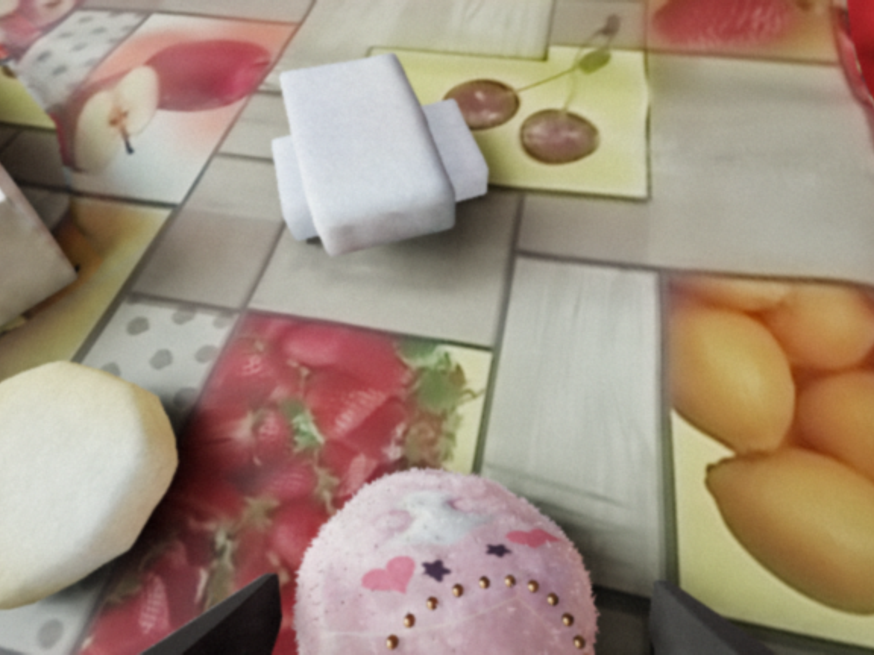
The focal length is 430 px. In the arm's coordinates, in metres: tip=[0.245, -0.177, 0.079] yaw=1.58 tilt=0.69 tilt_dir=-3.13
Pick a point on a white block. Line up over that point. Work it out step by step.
White block: pixel (384, 161)
Where the gripper would land: (461, 598)
Error right in the picture ≈ -0.032 m
Error up in the picture ≈ 0.136 m
Picture right, in the arm's axes = (cos(yaw), sin(yaw)) = (cos(1.58), sin(1.58)) = (-0.009, 1.000)
Picture up, in the arm's axes = (-sin(yaw), cos(yaw)) = (-1.000, -0.009)
Move = error right * picture right + error up * picture up = -0.032 * (-0.009, 1.000) + 0.136 * (-1.000, -0.009) = (-0.136, -0.033) m
New position = tip + move = (0.245, -0.177) + (-0.136, -0.033) = (0.109, -0.210) m
Distance to move = sqrt((-0.136)^2 + (-0.033)^2) = 0.140 m
Already lined up (within 0.02 m)? 0.140 >= 0.02, so no
